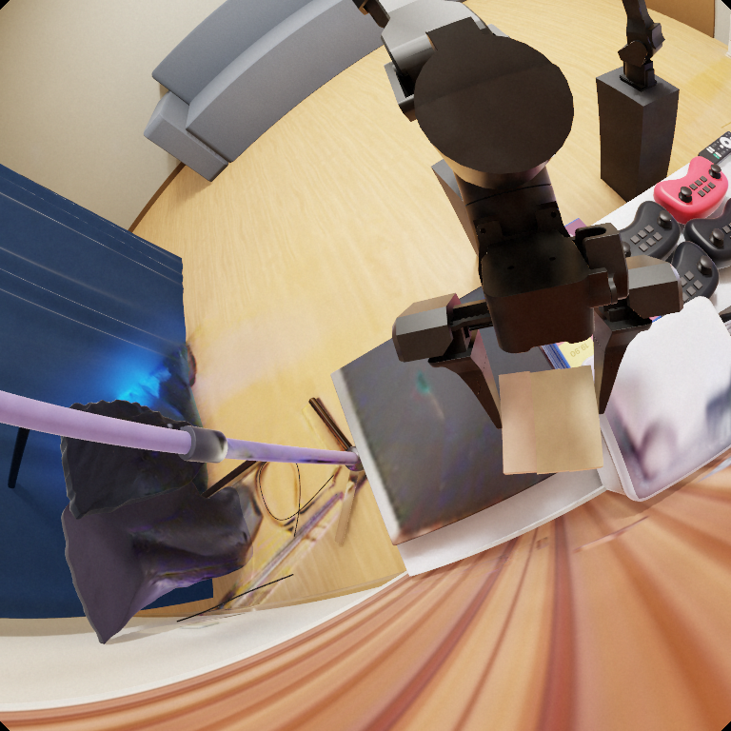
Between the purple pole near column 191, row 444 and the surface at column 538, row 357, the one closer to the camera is the surface at column 538, row 357.
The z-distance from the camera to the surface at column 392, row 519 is 40.1cm.
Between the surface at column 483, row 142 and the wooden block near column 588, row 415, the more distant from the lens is the wooden block near column 588, row 415.
